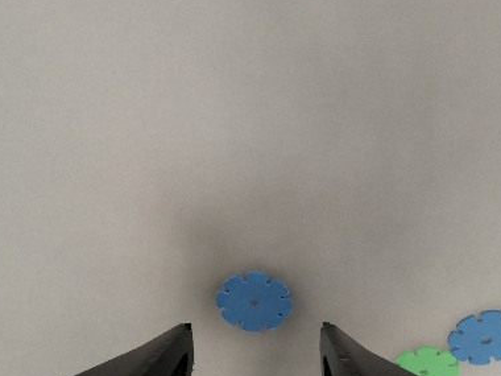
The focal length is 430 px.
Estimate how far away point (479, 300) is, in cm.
18.6
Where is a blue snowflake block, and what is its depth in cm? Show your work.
Position in the image: (239, 306)
Endpoints: (216, 301), (291, 301)
Size in pixels = 291 - 216 = 75 px
True size: about 3.3 cm
Distance from the camera = focal length * true size / size in pixels = 430 * 3.3 / 75 = 18.9 cm
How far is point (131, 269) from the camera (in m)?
0.183
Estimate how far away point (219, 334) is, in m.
0.201
